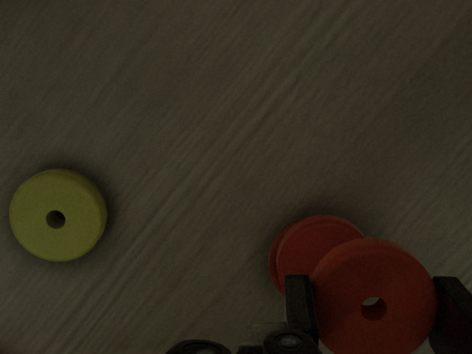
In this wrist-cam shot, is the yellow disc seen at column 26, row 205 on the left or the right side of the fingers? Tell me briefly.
That's left.

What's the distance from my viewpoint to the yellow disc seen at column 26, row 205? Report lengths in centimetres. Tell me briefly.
Depth: 21.4 centimeters.

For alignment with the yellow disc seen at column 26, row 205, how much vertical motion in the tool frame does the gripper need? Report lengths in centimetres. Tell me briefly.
Looks like 1.6 centimeters up.

